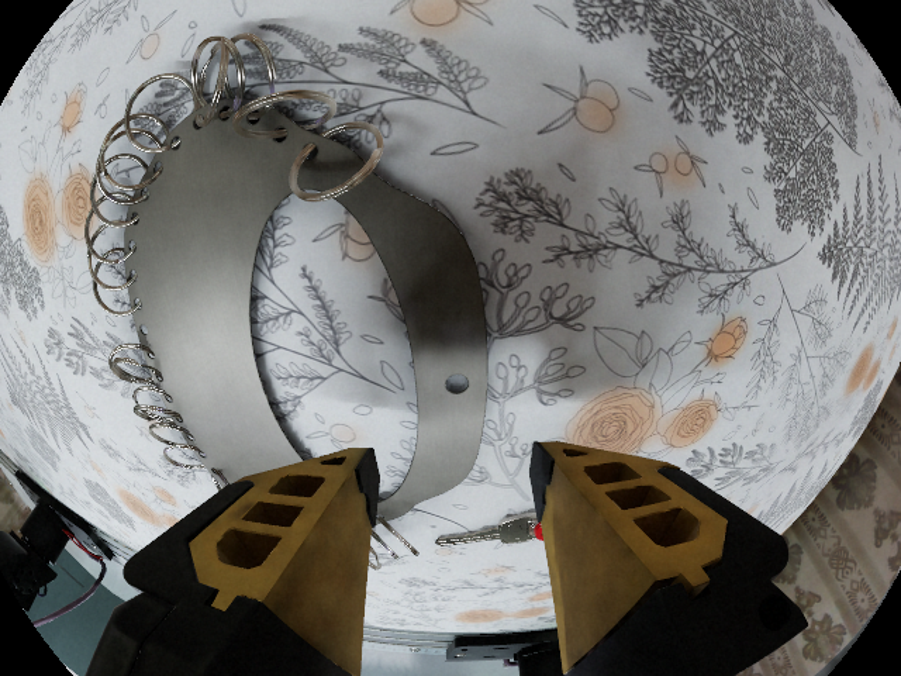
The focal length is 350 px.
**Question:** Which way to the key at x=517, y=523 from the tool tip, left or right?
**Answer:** right

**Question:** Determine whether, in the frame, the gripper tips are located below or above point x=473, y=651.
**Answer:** Above

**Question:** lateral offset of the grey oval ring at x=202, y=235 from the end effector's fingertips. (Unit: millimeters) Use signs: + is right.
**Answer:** -70

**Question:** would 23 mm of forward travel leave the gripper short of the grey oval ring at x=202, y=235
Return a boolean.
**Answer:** False

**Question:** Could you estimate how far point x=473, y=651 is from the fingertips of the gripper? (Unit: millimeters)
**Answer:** 296

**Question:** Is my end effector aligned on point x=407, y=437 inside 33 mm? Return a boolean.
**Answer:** True

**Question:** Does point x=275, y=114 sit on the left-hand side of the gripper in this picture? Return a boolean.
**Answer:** True

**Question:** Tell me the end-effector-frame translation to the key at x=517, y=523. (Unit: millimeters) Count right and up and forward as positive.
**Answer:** 28, -60, 18

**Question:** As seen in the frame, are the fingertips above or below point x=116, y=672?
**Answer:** Above

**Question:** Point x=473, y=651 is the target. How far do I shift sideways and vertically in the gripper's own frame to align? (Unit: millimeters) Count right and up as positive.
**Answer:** 20, -295

